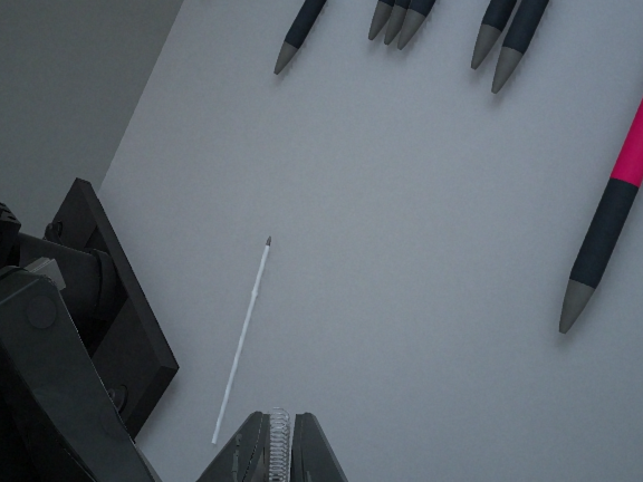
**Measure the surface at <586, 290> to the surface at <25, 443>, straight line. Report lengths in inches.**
7.0 in.

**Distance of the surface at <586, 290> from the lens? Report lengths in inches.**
11.7 in.

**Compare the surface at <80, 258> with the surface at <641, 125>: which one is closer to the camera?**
The surface at <641, 125>.

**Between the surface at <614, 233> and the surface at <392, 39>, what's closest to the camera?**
The surface at <614, 233>.

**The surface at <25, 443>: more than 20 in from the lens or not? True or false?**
False.

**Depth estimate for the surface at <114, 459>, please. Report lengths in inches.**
8.7 in.

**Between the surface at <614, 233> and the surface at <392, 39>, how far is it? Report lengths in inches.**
6.4 in.

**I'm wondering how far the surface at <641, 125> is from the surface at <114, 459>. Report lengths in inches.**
7.6 in.

